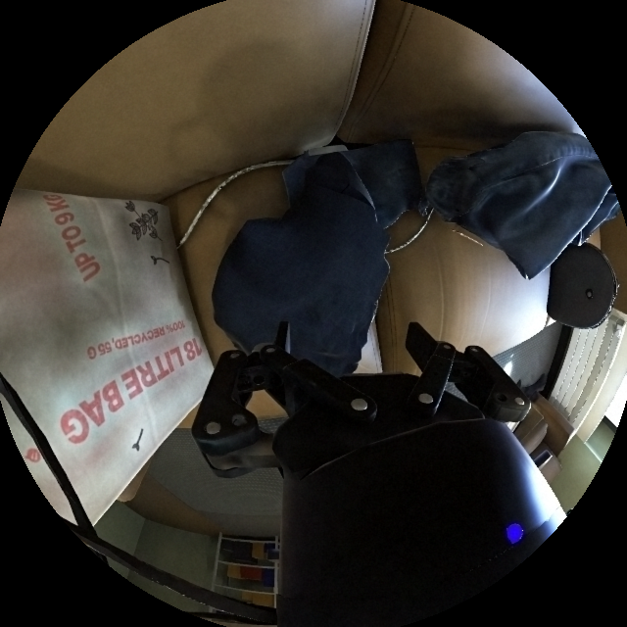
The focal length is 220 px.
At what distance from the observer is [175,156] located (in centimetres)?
16.4

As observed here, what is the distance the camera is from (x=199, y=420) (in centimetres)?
6.3

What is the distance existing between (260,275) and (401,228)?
0.785 ft

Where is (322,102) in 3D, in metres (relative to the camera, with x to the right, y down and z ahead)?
(0.010, -0.216, 0.157)

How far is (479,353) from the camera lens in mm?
103

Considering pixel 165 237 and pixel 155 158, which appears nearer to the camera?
pixel 155 158

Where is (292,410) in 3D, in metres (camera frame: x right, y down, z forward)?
(-0.010, 0.046, 0.098)

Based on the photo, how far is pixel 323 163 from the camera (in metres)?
0.24

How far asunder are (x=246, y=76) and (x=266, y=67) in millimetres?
18

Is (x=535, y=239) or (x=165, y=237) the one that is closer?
(x=535, y=239)

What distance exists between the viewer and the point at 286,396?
98 millimetres

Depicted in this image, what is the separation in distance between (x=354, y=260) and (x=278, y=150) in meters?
0.19

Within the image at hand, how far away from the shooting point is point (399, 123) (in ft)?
0.70

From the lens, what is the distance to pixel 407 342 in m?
0.16

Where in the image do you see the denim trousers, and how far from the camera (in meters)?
[492,199], 0.178 meters

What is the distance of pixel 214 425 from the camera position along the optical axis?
63 mm

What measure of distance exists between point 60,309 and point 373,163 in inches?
16.28

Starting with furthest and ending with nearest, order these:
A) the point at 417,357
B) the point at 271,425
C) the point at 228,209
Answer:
the point at 271,425, the point at 228,209, the point at 417,357
